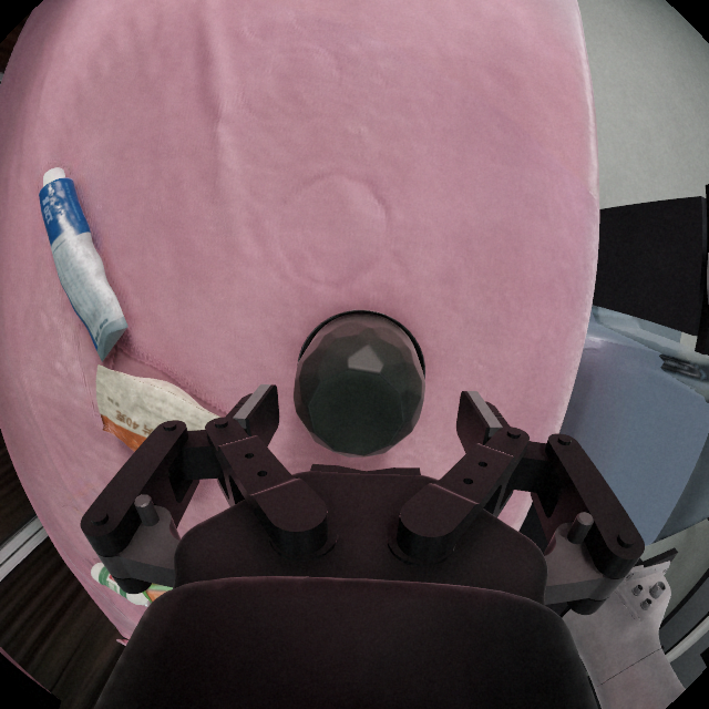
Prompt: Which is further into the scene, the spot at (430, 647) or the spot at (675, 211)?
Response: The spot at (675, 211).

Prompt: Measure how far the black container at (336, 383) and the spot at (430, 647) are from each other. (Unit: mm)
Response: ~130 millimeters.

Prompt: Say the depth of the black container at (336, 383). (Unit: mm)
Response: ~148 millimeters.

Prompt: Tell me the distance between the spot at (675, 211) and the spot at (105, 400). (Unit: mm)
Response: ~560 millimeters.

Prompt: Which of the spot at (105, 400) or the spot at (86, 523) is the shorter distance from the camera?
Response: The spot at (86, 523).

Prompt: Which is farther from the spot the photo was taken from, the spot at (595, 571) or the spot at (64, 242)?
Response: The spot at (64, 242).

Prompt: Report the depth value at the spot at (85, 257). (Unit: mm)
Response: ~190 millimeters.

